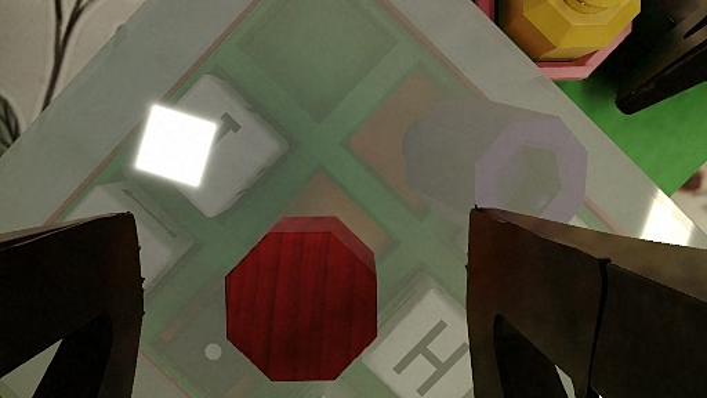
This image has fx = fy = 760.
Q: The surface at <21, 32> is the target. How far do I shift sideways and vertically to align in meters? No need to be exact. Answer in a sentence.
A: Relative to where the gripper currently aims, the surface at <21, 32> lies 0.07 m to the left and 0.01 m up.
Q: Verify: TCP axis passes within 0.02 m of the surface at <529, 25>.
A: nope
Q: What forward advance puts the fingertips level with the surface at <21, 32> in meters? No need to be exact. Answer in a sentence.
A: Measured along the approach axis, the fingertips are short of the surface at <21, 32> by 0.08 m.
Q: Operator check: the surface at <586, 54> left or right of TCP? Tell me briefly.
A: The surface at <586, 54> is positioned to the gripper's right.
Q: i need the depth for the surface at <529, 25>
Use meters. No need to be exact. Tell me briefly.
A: The surface at <529, 25> is at a depth of 0.15 m.
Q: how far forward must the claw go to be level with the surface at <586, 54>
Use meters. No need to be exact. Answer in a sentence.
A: The forward distance from the fingertips along the gripper's axis to the surface at <586, 54> is 0.07 m.
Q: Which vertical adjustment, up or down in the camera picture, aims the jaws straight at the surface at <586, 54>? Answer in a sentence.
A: Judging by the wrist camera, the tool tip reaches alignment with the surface at <586, 54> by moving up.
